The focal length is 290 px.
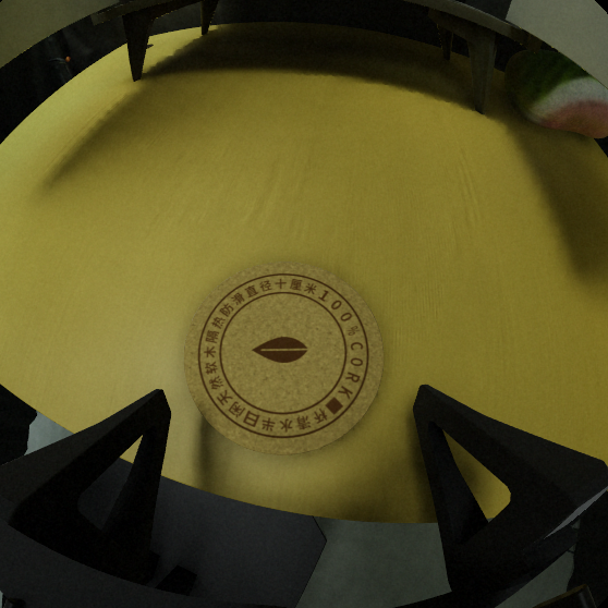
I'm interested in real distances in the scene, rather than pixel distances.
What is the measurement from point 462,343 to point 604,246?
26.0cm

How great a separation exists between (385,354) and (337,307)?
0.035 m

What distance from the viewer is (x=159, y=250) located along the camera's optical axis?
0.168m

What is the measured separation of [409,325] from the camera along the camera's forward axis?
0.501 ft

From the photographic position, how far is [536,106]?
252 mm

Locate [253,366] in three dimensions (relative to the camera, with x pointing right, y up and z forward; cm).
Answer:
(-2.4, -3.0, 13.4)

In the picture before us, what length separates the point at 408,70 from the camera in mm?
320

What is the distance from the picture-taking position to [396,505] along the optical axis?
0.113 meters

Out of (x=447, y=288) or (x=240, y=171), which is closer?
(x=447, y=288)

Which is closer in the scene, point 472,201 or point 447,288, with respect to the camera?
point 447,288

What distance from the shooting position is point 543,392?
0.446 ft

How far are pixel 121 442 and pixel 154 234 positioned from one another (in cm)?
14.4

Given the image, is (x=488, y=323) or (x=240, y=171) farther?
(x=240, y=171)

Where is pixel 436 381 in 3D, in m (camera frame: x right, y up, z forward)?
(0.070, -0.041, 0.140)

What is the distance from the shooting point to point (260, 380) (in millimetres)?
132

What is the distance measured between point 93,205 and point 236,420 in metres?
0.205

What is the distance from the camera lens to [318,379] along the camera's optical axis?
13.3 centimetres
